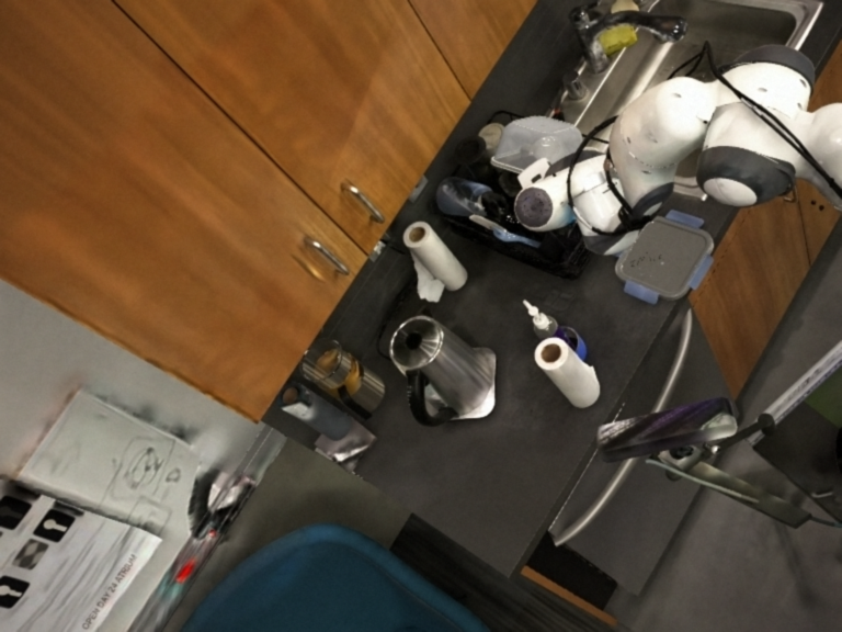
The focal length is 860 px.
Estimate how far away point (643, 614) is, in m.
2.35
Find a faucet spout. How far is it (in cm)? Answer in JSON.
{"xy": [660, 31], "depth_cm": 184.7}
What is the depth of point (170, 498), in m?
1.98
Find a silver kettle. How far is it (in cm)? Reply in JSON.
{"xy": [465, 372], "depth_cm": 175.9}
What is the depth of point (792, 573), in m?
2.23
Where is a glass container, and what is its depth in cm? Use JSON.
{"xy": [337, 379], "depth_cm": 183.9}
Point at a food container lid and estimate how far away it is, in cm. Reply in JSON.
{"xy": [652, 268], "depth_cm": 180.5}
